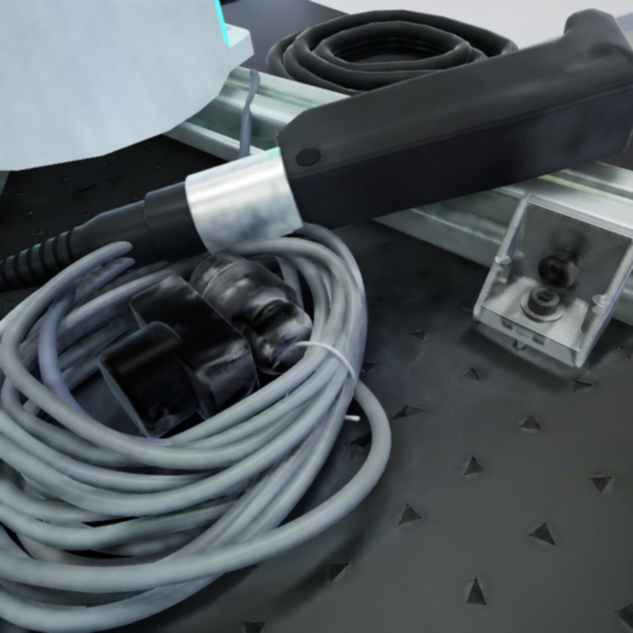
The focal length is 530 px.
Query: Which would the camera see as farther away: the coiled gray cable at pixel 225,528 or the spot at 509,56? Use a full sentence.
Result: Out of the coiled gray cable at pixel 225,528 and the spot at 509,56, the one further from the camera is the spot at 509,56.
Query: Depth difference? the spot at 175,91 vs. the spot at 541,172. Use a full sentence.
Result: The depth offset of the spot at 175,91 relative to the spot at 541,172 is 1.3 in.
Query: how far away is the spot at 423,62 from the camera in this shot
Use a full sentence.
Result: The depth at the spot at 423,62 is 14.3 in.
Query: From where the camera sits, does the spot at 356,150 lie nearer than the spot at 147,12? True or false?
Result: true
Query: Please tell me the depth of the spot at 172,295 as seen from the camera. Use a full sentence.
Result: The image puts the spot at 172,295 at a depth of 7.0 in.
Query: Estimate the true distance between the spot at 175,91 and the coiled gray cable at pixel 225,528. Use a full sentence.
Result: Between the spot at 175,91 and the coiled gray cable at pixel 225,528, the distance is 6.9 in.
